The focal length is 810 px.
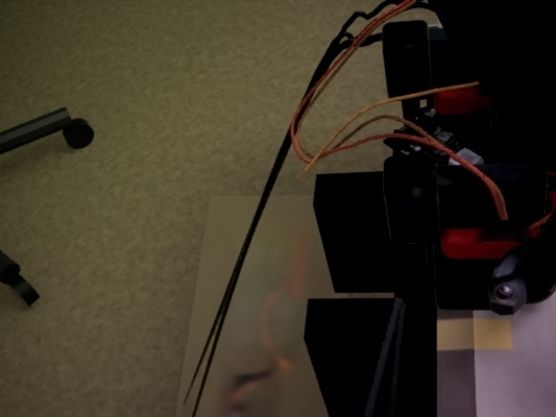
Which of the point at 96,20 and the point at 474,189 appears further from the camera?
the point at 96,20

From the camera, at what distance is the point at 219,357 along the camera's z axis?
47.33 inches

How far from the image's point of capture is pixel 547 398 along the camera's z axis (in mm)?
302

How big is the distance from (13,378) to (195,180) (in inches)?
17.99

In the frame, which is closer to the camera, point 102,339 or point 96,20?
point 102,339

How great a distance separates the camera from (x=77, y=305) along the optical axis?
131.8 centimetres

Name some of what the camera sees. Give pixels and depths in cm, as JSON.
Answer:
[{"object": "black cable", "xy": [271, 175], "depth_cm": 52.5}]

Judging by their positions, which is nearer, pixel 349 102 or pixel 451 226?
pixel 451 226

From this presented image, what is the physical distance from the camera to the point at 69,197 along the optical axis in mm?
1488

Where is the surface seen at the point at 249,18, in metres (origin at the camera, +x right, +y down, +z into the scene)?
(-0.060, -0.408, 1.739)

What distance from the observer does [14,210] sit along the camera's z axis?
1495 millimetres

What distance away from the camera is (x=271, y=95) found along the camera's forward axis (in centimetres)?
156.2

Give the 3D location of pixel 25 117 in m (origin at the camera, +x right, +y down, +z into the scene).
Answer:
(-0.523, -0.189, 1.669)

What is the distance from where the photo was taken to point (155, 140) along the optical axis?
1.544 meters

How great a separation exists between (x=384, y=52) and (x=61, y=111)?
122.5cm

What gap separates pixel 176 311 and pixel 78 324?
0.163 metres

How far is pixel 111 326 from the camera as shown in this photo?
1278mm

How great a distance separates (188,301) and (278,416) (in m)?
0.255
